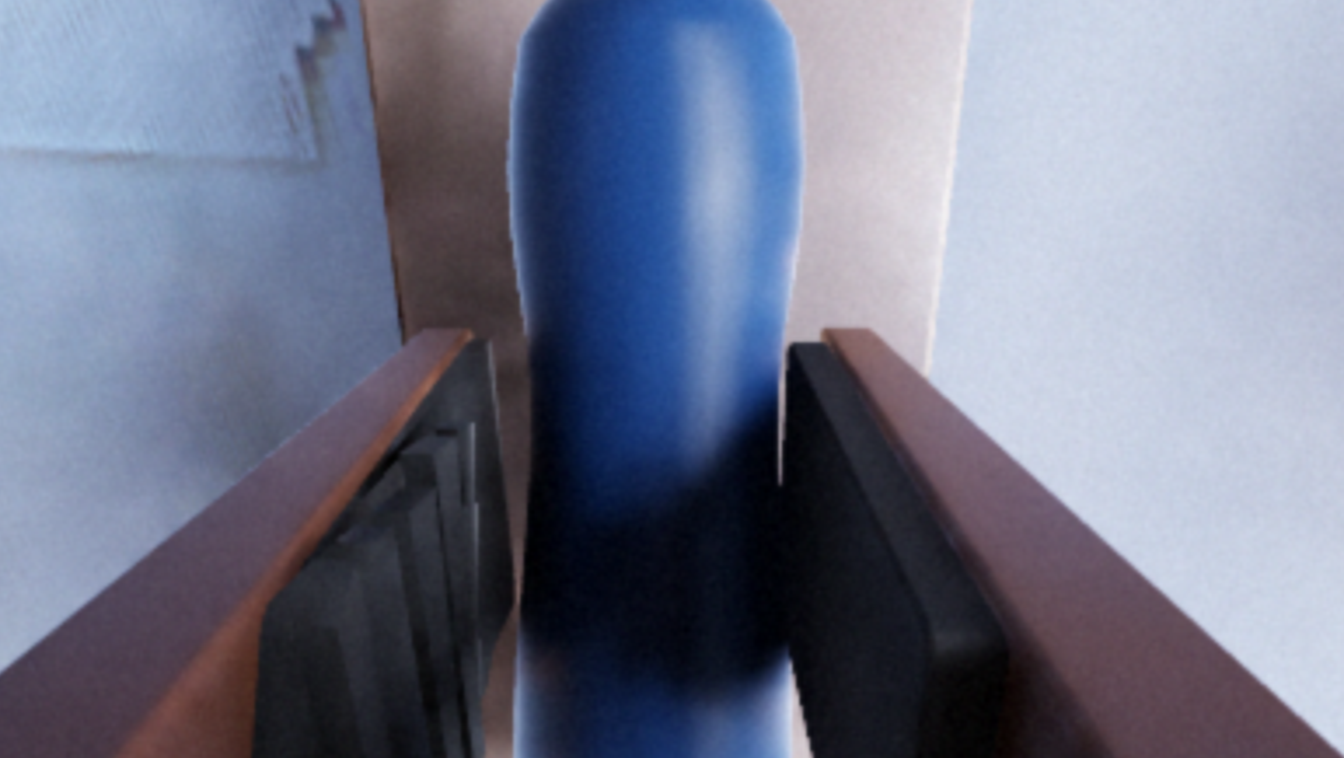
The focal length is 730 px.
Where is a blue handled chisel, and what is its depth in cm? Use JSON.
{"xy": [685, 207], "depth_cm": 4.5}
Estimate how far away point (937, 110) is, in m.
0.075
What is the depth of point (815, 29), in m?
0.074
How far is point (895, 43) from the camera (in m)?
0.074
